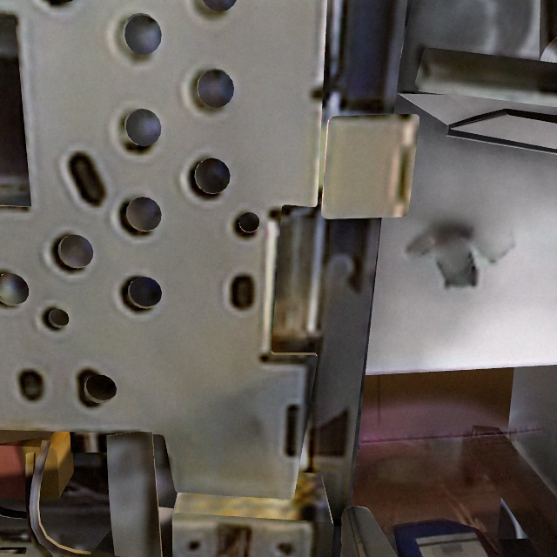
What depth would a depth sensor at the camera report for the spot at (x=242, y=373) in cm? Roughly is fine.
Around 7 centimetres.
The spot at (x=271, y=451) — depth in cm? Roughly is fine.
Around 8 centimetres.
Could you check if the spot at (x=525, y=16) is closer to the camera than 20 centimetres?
Yes.
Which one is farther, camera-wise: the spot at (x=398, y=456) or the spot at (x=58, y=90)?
The spot at (x=398, y=456).
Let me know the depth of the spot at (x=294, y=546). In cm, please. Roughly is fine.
Around 8 centimetres.
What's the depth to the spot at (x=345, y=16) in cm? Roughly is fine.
Around 7 centimetres.
